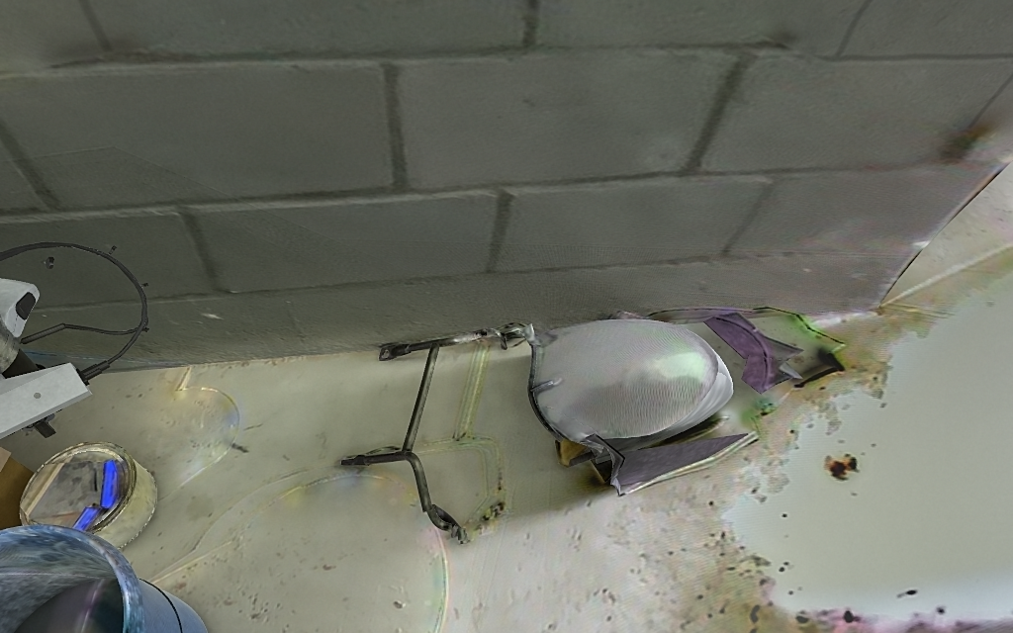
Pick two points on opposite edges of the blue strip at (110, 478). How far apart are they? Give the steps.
Actual span ≈ 7.3 cm
Endpoints: (108, 508), (112, 460)
Span in the image = √((112 − 108)² + (508 − 460)²) = 48 px
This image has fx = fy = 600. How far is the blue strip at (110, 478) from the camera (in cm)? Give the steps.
Distance from the camera = focal length × actual span / span in the image = 600 × 7.3 / 48 = 91.2 cm
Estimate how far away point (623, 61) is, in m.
0.73
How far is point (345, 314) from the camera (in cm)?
106.1
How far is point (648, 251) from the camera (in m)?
1.04
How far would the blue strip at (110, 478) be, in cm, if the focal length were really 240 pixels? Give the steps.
Distance from the camera = focal length × actual span / span in the image = 240 × 7.3 / 48 = 36.5 cm
